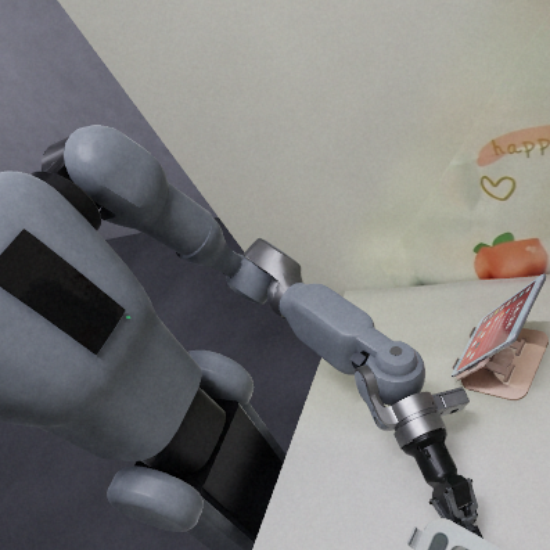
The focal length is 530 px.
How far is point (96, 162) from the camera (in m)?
0.691
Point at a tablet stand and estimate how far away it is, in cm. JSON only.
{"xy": [499, 377], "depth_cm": 89.0}
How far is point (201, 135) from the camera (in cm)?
96.6
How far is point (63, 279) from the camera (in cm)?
60.5
